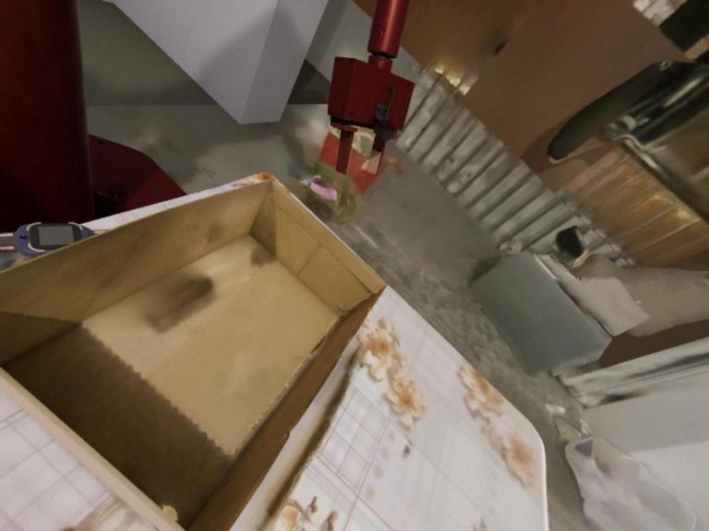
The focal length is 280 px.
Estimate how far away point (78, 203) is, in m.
0.485
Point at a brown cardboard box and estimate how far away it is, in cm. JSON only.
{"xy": [216, 337], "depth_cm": 35.3}
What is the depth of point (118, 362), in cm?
28.8
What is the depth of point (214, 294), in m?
0.384
